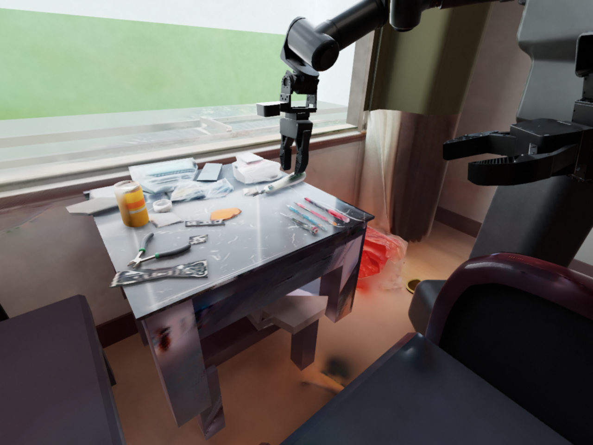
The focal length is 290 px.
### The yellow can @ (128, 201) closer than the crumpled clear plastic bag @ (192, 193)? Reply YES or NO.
YES

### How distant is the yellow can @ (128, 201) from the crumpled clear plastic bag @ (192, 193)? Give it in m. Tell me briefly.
Estimated: 0.187 m.

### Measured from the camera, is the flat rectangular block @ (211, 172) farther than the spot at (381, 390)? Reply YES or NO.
YES

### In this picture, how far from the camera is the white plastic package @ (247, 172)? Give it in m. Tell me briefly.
0.902 m, roughly.

